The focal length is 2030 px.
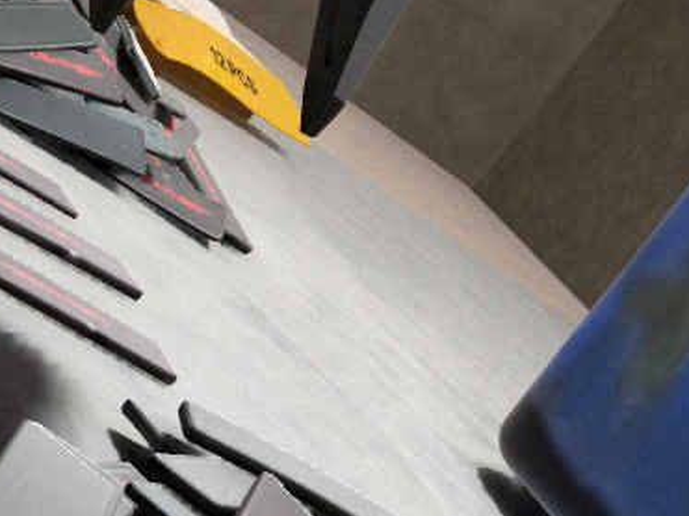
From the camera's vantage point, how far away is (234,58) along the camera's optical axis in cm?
106.7

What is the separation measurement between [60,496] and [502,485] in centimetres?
40.0

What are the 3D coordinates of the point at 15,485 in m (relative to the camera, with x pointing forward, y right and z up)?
(0.342, -0.055, -0.038)

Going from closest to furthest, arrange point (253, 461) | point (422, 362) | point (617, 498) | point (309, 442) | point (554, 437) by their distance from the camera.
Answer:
point (253, 461)
point (309, 442)
point (617, 498)
point (554, 437)
point (422, 362)

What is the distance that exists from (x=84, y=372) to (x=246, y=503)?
3.86 inches

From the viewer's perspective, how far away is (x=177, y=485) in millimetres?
417

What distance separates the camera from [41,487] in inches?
13.77

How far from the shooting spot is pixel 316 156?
1203 mm

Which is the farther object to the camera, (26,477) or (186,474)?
(186,474)

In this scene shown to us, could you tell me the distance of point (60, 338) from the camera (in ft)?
1.687

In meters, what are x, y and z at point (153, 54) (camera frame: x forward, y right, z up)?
(1.049, -0.099, 0.105)

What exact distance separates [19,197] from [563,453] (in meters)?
0.199

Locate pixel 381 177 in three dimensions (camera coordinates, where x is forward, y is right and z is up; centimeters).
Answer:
(136.3, 2.5, 5.4)

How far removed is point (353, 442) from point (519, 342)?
18.73 inches

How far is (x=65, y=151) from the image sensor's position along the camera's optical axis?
0.720m

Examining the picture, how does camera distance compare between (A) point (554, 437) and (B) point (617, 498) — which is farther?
(A) point (554, 437)

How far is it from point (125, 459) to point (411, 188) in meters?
0.975

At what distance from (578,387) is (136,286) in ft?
0.556

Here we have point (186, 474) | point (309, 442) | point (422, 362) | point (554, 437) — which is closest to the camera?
point (186, 474)

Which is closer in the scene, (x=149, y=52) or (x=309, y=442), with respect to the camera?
(x=309, y=442)

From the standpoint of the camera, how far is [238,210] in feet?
2.815

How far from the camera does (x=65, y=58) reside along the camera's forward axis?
725 millimetres

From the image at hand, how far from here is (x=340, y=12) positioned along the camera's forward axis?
0.450 m
